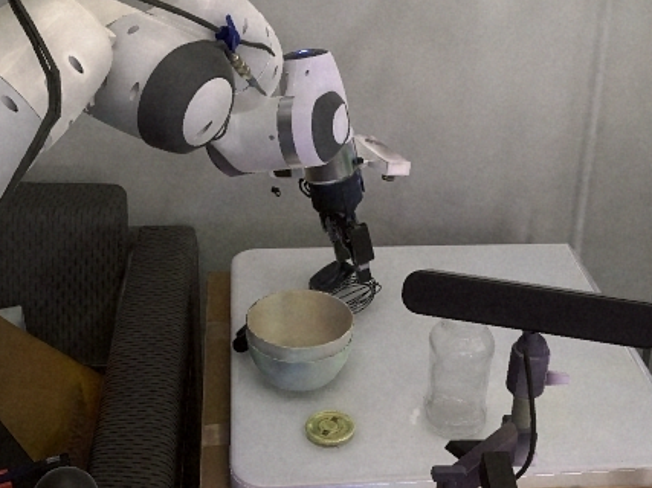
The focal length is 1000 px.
(1) Distance of the green bowl at [322, 369] from the lens?
Solution: 135cm
(2) distance from camera to the clear glass jar at [449, 412]?
Solution: 129cm
(3) Measured from the camera, is point [561, 101] farther than the round yellow disc at [332, 429]? Write 1 for yes and 0 for no.
Solution: 1
